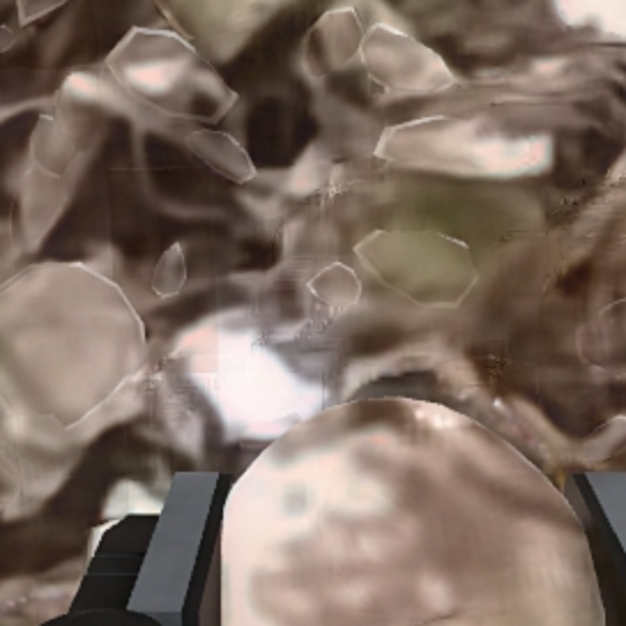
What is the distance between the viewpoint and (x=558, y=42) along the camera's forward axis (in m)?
0.208

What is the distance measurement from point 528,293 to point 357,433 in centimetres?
5.7

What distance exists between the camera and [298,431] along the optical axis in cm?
14.6

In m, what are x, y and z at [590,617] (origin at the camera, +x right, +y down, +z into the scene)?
(0.026, 0.029, 0.127)

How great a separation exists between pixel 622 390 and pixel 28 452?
0.318ft

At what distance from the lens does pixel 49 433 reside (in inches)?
8.74

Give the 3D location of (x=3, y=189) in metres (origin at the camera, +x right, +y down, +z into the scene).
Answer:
(-0.053, -0.021, 0.228)

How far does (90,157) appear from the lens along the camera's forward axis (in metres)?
0.219

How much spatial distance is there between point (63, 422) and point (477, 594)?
0.116 m

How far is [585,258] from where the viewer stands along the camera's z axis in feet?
0.663

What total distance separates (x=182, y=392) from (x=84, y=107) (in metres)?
0.049

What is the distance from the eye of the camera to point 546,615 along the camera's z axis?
4.64 inches

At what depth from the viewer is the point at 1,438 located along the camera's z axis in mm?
221

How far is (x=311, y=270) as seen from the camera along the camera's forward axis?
0.684 ft

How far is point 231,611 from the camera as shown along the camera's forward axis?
5.47 inches

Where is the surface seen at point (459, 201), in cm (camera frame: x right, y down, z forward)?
(2.2, -1.6, 19.4)
